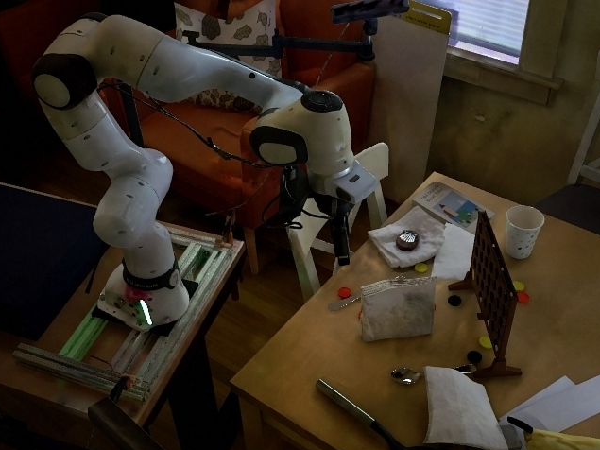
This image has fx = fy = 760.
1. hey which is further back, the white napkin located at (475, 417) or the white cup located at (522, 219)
The white cup.
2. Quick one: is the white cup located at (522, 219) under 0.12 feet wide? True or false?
False.
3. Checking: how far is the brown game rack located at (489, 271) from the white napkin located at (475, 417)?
~1.0 feet.
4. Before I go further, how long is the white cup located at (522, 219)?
~0.4 feet.
